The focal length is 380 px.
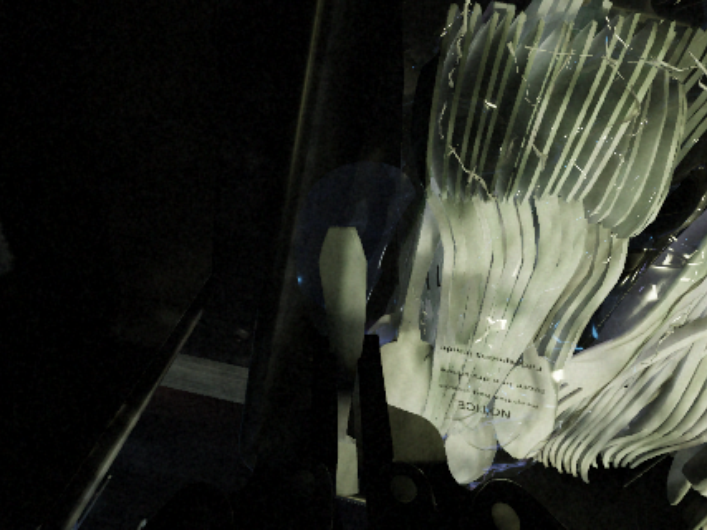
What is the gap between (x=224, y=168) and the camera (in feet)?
0.58

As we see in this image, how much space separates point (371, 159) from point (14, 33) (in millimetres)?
126

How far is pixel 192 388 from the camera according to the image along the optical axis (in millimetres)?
1504

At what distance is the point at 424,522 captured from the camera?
72mm

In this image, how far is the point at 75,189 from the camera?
0.08 metres

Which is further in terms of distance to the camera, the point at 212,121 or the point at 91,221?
the point at 212,121

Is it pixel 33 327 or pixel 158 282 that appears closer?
pixel 33 327

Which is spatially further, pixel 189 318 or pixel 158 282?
pixel 189 318

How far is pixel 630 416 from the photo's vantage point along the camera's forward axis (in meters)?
0.18

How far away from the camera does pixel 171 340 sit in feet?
0.55

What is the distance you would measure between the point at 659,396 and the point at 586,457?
0.05 metres

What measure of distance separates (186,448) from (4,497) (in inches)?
77.94

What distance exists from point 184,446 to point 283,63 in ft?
6.54

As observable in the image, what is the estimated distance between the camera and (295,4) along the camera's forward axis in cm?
14.2

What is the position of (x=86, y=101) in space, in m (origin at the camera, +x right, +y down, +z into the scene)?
(-0.060, -0.037, 0.081)

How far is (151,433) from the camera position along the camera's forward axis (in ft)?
5.59

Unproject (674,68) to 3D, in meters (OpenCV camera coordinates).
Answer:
(0.063, -0.038, 0.080)
